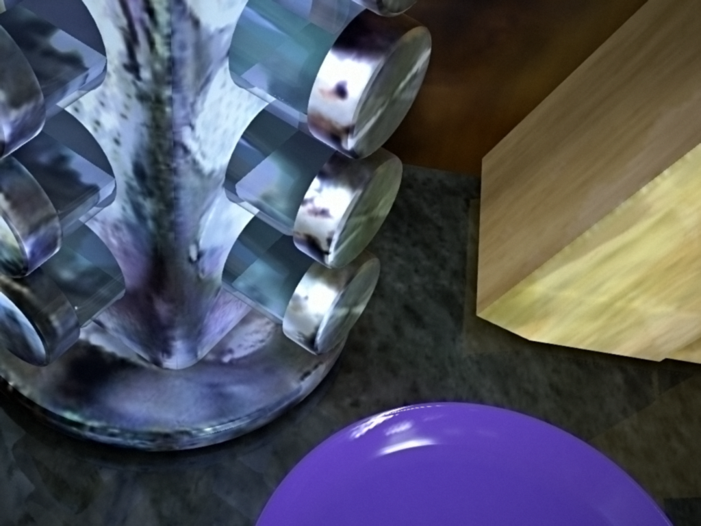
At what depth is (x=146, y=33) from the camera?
0.277 meters

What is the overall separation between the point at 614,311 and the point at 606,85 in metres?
0.103

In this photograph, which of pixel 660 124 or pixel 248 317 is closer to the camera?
pixel 660 124

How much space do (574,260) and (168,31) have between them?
21.6 cm

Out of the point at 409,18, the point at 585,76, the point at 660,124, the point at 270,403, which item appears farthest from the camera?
the point at 585,76

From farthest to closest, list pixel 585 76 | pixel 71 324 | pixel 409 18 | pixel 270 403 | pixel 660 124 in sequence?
pixel 585 76 → pixel 270 403 → pixel 660 124 → pixel 71 324 → pixel 409 18

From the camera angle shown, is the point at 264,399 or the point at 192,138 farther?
the point at 264,399

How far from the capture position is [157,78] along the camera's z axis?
28.9cm

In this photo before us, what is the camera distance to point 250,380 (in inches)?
16.47

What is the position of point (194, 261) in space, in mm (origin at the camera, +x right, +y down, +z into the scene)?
(-58, -1, 361)

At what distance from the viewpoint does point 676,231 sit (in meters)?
0.398

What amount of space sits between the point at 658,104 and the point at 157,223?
0.208m

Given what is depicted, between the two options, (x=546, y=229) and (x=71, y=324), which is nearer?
(x=71, y=324)

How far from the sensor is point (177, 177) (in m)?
0.322

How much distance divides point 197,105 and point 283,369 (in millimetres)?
156

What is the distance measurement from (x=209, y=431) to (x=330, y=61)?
0.601 feet

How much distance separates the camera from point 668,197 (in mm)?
384

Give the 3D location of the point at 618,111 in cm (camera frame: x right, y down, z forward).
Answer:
(11.6, -6.5, 42.2)

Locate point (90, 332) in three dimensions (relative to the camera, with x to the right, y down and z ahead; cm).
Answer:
(-11.3, 3.0, 42.1)

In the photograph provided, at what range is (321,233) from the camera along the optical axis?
0.330m

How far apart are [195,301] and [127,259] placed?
0.103ft

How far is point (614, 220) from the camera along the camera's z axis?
397mm

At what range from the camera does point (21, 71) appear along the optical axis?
270 millimetres
